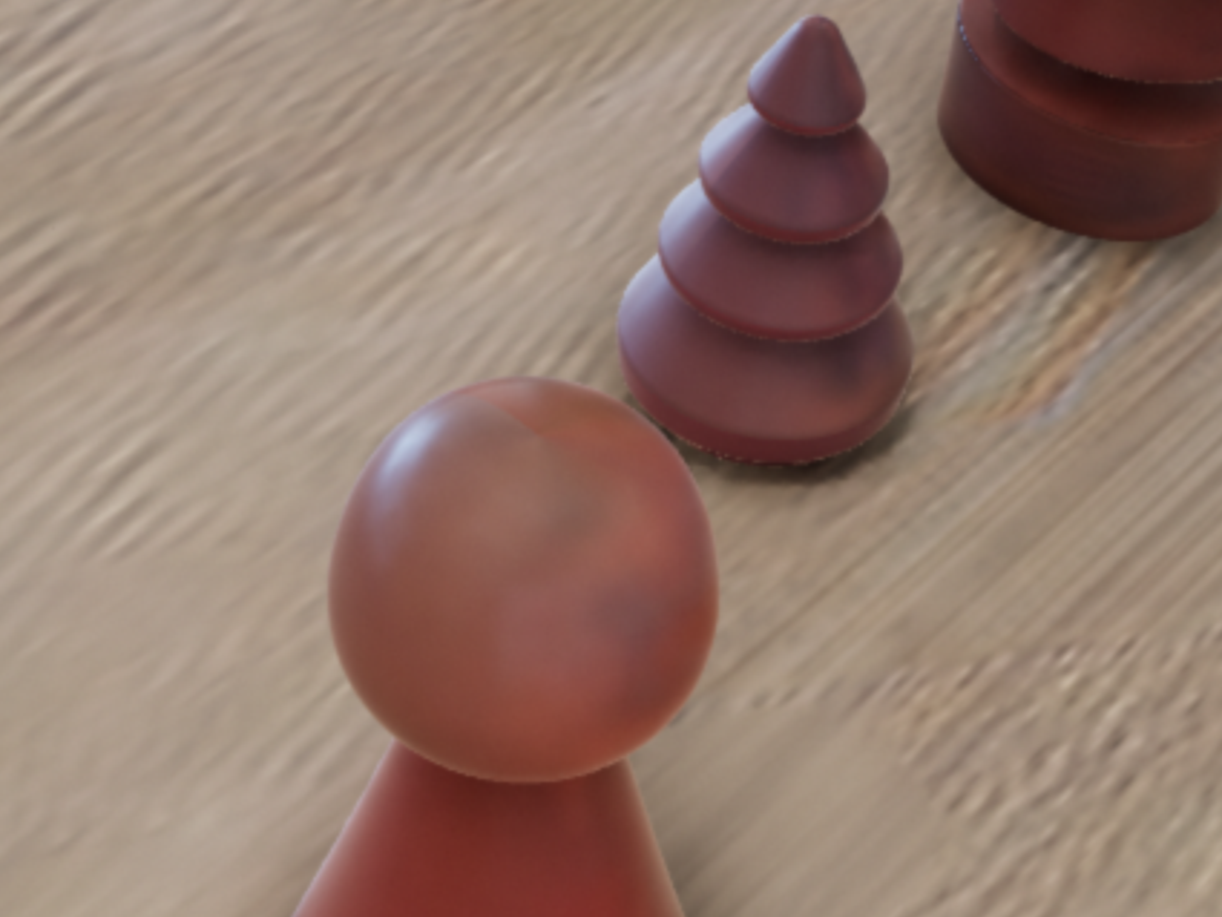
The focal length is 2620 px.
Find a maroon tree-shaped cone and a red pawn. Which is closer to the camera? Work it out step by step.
Maroon tree-shaped cone: pixel (800, 268), depth ≈ 28.3 cm
Red pawn: pixel (513, 835), depth ≈ 21.6 cm
Depths: 21.6 < 28.3
Closer: red pawn
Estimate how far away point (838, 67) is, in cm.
27.3
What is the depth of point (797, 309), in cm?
28.4
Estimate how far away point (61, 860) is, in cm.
25.2
